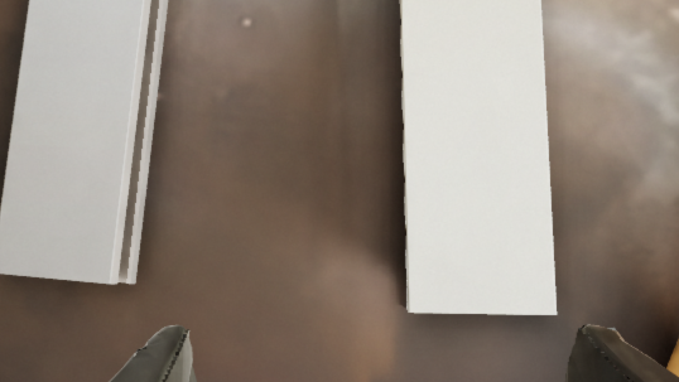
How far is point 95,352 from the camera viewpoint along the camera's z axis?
0.202m

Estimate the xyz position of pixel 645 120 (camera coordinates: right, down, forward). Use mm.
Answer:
(95, -22, 195)

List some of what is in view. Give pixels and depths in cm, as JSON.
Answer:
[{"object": "white profile", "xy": [82, 208], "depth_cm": 19.0}]

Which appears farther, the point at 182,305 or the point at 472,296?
the point at 182,305

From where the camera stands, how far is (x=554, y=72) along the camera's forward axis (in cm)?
20.0

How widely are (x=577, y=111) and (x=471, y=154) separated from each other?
0.043 meters

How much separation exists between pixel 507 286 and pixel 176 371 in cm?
11.5

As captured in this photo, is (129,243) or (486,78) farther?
(129,243)

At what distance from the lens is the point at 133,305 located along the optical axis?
0.203 meters

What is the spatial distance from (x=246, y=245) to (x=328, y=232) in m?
0.028

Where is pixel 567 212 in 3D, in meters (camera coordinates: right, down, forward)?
(0.071, 0.007, 0.193)

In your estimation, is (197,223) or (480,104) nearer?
(480,104)

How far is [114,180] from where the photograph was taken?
19.0cm

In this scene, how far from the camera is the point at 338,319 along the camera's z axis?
195 millimetres

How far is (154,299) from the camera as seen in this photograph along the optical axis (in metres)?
0.202

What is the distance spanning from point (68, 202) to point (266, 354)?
80mm

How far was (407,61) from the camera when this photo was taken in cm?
18.6

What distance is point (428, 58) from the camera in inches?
7.29
